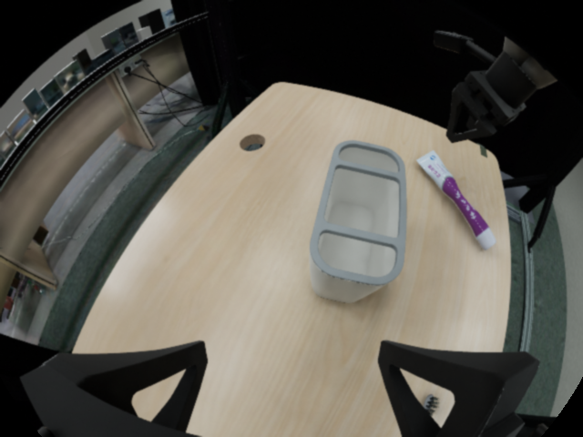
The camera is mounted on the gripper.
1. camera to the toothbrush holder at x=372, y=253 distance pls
272 mm
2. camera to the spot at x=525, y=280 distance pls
735 mm
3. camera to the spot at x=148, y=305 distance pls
257 mm
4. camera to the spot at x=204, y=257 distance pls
293 mm
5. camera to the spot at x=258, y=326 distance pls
246 mm
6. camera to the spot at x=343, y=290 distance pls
194 mm
